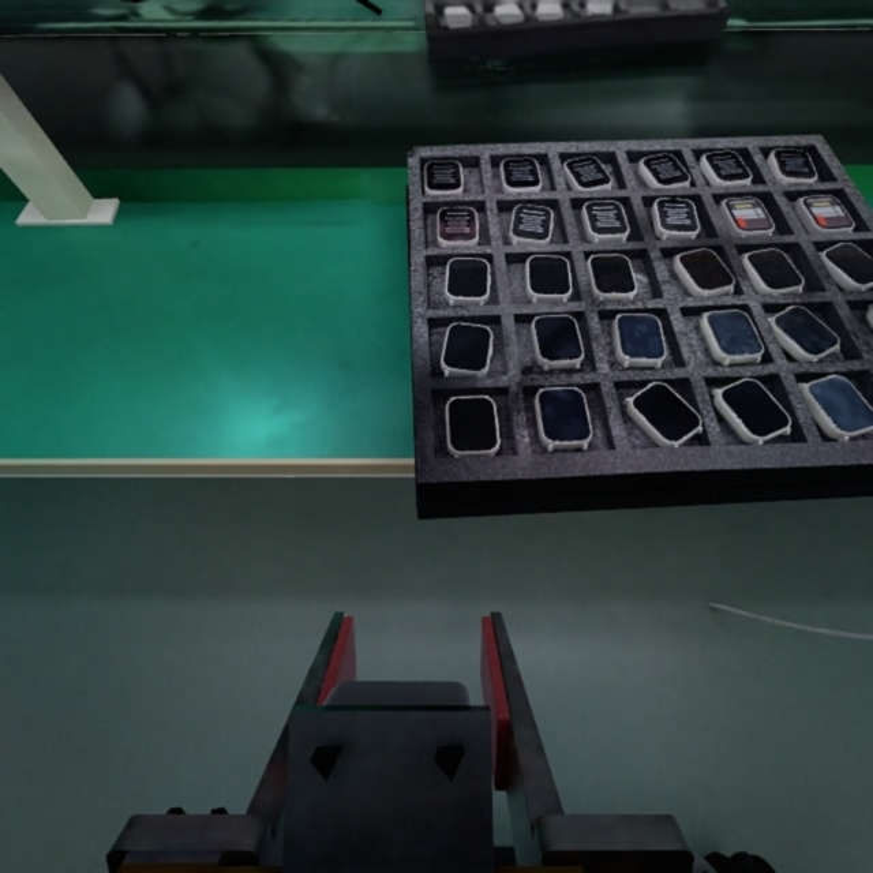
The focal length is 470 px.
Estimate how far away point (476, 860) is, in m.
0.060
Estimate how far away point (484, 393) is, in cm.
36.5
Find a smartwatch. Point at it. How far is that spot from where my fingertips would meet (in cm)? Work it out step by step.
Where the fingertips would meet: pixel (418, 645), depth: about 15.8 cm
Smartwatch: pixel (607, 276), depth: about 40.6 cm
Forward = object depth - fingertip depth = 40.6 - 15.8 = 24.8 cm
Right of the fingertips: about 15.4 cm
Down from the fingertips: about -20.9 cm
Straight-line distance = sqrt(forward^2 + right^2 + down^2) = sqrt(24.8^2 + 15.4^2 + (-20.9)^2) = 35.9 cm
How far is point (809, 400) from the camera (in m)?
0.353
